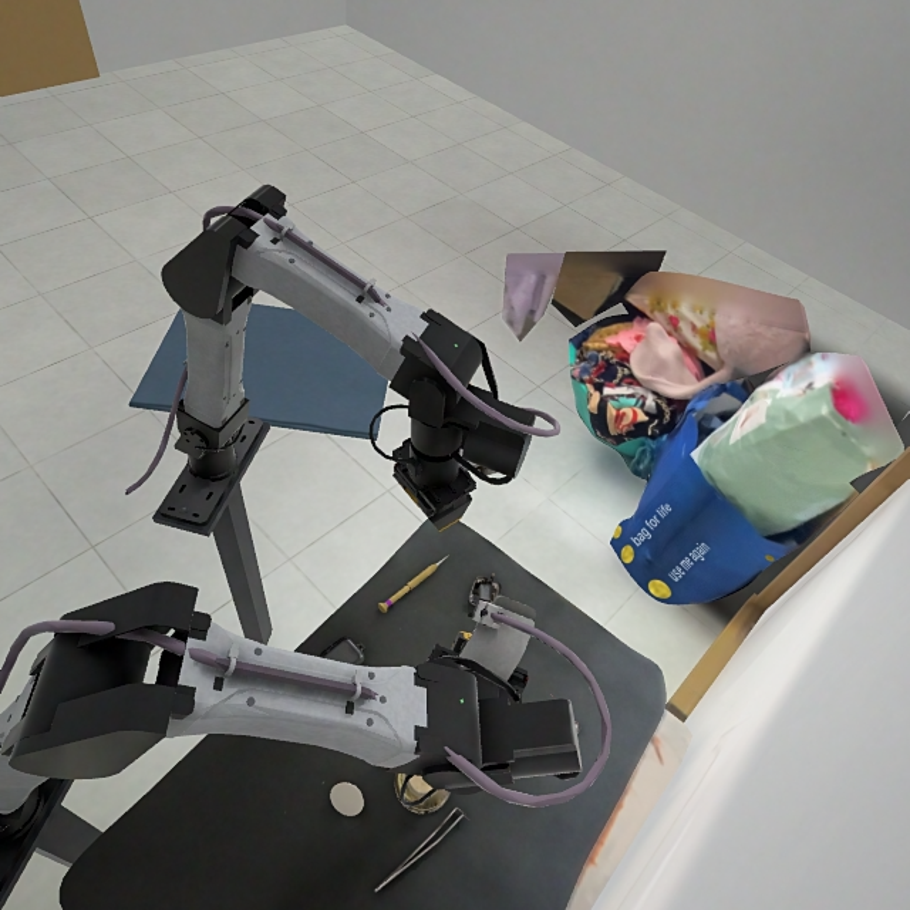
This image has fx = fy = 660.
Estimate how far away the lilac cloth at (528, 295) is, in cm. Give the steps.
Actual size ≈ 16.5 cm
Opposite edges: (503, 294), (550, 297)
Size in pixels = √((550 - 503)² + (297 - 294)²) = 47 px
Distance from the camera = focal length · actual size / size in pixels = 660 · 16.5 / 47 = 231.7 cm
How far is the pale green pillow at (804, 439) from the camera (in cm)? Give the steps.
Actual size ≈ 23.6 cm
Opposite edges: (773, 372), (823, 481)
Size in pixels = √((823 - 773)² + (481 - 372)²) = 120 px
Distance from the camera = focal length · actual size / size in pixels = 660 · 23.6 / 120 = 129.8 cm
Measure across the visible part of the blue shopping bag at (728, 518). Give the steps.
Actual size ≈ 39.6 cm
Opposite edges: (661, 448), (771, 563)
Size in pixels = √((771 - 661)² + (563 - 448)²) = 159 px
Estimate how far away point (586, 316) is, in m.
2.259
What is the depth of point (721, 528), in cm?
143.6
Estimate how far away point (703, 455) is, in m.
1.463
